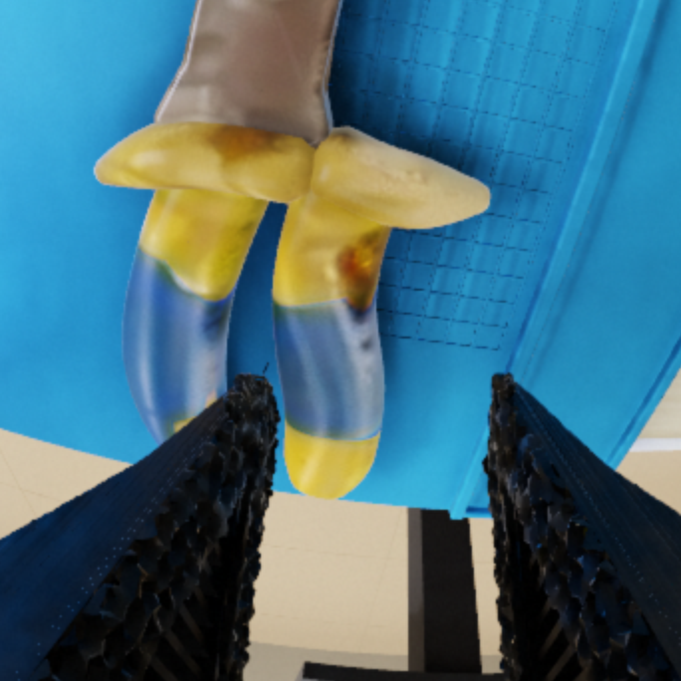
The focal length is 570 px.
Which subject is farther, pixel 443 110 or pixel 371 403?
pixel 371 403

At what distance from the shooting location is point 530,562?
3.19 inches

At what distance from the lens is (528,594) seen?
0.261ft

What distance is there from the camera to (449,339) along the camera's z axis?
14.2cm

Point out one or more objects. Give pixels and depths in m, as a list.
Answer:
- yellow blue pliers [267,146]: 0.094 m

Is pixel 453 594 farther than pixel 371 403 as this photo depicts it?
Yes

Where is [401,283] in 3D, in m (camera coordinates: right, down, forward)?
(0.014, -0.013, 0.131)

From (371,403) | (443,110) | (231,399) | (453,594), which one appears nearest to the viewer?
(231,399)

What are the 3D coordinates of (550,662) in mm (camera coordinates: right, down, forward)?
(30, 50, 72)

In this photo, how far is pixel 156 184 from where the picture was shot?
0.098m

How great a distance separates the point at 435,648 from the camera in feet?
1.188

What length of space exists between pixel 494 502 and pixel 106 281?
0.353ft

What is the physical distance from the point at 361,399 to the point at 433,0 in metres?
0.089

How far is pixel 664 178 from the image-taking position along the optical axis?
0.108 metres

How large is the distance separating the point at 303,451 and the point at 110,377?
0.063 metres

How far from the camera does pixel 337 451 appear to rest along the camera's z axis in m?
0.147

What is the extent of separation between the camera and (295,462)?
0.509 ft

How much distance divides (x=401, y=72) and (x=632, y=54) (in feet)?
0.153
